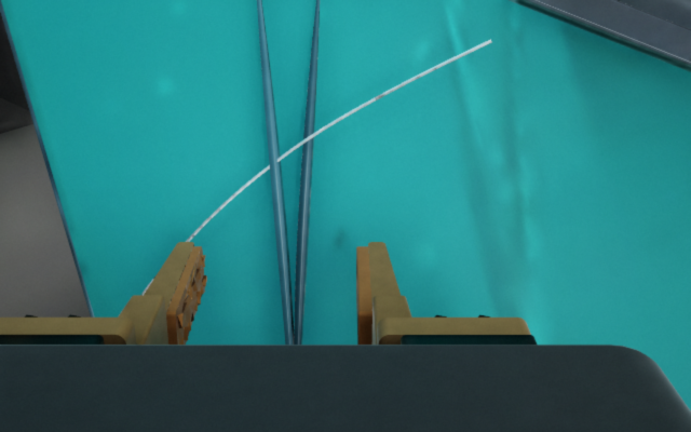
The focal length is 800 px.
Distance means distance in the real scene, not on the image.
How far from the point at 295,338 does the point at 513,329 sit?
99 millimetres

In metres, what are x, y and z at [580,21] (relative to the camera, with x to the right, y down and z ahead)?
(0.068, -0.057, 0.232)

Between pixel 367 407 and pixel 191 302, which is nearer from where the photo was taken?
pixel 367 407

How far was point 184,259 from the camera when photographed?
195 millimetres

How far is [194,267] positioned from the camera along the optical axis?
0.637 ft

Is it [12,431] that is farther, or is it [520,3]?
[520,3]

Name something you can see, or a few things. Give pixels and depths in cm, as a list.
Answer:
- dark tweezers (275, 169): 23.0 cm

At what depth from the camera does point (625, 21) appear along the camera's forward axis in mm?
232

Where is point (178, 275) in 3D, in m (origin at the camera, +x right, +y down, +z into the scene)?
(-0.039, 0.014, 0.187)

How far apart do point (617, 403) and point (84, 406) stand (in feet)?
0.250

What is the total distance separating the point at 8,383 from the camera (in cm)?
12.0

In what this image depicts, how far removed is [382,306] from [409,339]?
28mm

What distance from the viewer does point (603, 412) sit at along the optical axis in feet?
0.371

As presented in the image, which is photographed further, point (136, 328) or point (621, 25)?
point (621, 25)

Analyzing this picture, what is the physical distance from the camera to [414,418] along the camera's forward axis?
0.366 ft

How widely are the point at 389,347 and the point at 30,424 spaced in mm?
54

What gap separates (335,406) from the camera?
0.114 meters

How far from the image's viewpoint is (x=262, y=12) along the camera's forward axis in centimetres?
23.6
